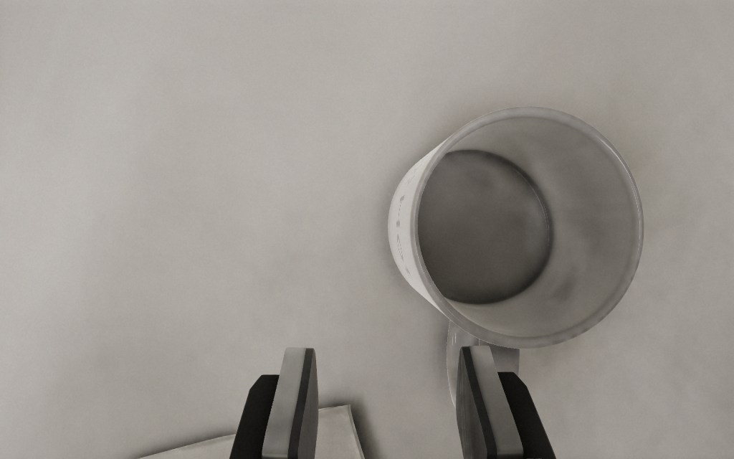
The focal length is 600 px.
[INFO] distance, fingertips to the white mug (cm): 16.1
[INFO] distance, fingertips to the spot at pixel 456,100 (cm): 18.3
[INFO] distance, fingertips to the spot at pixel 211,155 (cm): 18.4
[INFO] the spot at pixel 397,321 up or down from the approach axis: down
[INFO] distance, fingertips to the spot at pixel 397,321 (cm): 15.2
